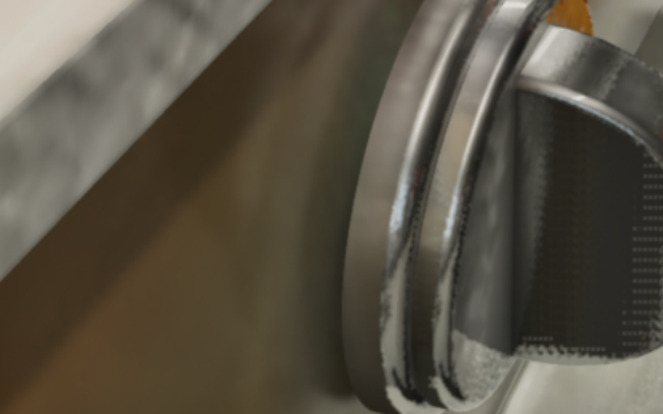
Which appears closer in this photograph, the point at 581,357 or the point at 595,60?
the point at 595,60

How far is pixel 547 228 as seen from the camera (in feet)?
0.449

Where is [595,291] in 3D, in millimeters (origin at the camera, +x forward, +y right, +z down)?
(140, 29, 9)

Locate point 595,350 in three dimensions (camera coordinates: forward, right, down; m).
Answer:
(0.146, 0.030, 0.017)

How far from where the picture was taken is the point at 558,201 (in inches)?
5.25

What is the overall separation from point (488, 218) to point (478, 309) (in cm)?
1.1

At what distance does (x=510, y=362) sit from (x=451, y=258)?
0.036 m

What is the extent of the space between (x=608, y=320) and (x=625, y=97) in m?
0.029

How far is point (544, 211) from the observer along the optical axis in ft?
0.444

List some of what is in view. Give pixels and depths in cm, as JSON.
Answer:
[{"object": "oven knob", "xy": [585, 243], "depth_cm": 13.6}]

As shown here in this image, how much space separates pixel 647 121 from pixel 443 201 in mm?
22

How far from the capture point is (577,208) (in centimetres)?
13.3

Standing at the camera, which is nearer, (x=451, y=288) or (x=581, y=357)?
(x=451, y=288)

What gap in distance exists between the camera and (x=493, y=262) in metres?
0.135

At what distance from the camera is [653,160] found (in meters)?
0.125

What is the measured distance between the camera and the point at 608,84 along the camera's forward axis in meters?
0.126

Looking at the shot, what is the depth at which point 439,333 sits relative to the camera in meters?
0.126
